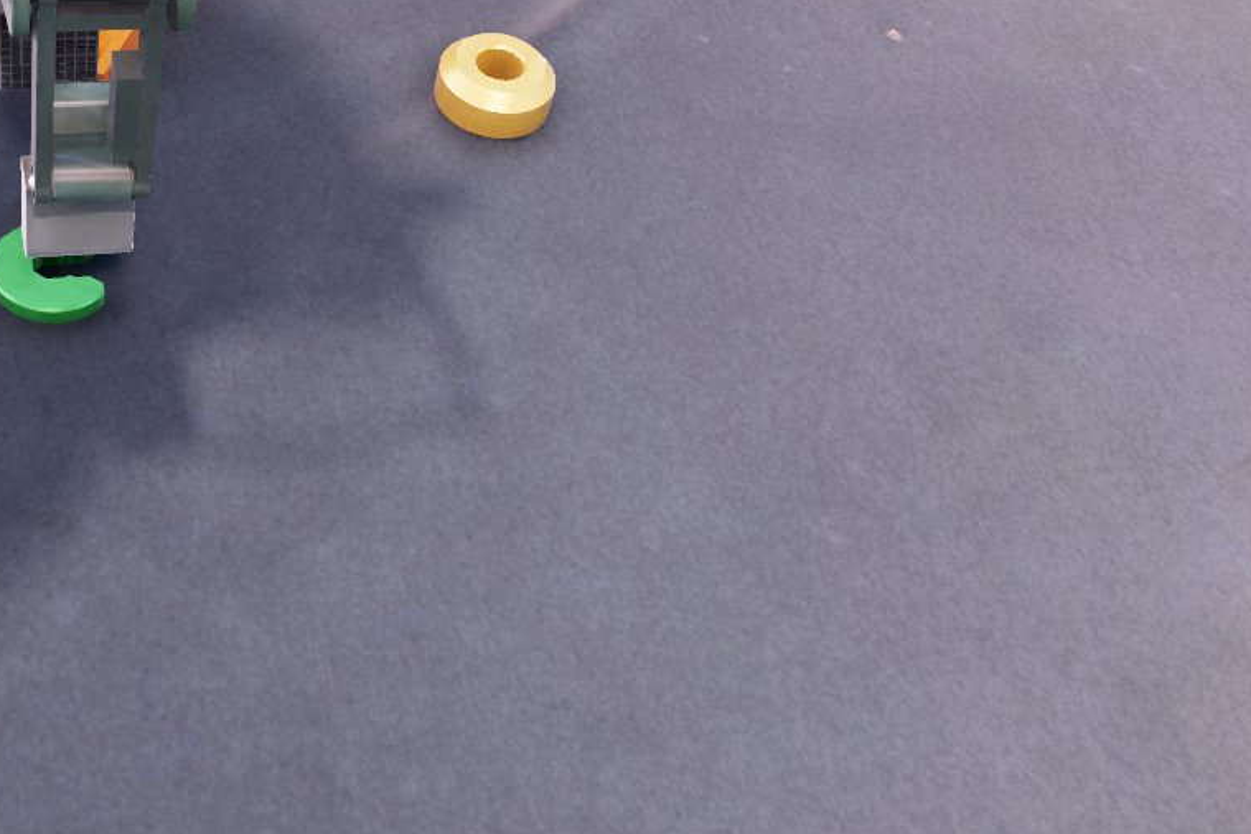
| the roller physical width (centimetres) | 2.5 |
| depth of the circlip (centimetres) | 35.4 |
